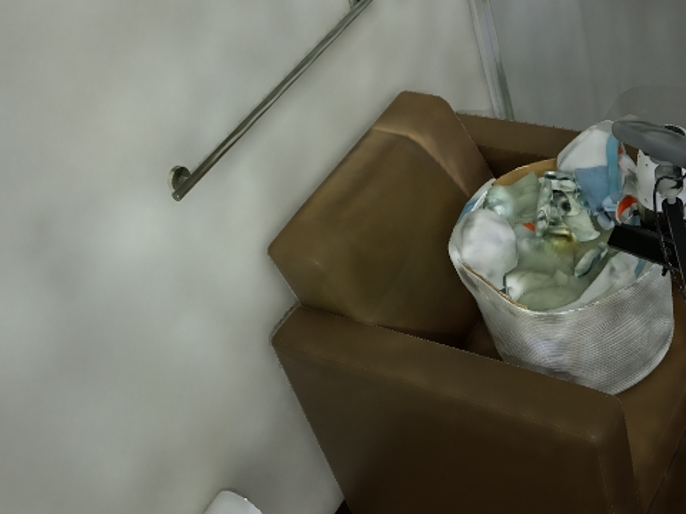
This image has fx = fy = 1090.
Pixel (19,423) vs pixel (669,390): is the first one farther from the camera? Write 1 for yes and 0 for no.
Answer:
0
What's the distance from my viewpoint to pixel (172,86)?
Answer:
1.90 meters.
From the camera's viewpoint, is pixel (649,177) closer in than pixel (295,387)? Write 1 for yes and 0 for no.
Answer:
1
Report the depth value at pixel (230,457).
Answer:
2.22 meters.
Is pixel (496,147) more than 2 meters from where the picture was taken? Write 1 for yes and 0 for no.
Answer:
1
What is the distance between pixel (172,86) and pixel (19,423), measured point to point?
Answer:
0.62 meters.
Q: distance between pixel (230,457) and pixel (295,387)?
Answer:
0.19 meters.
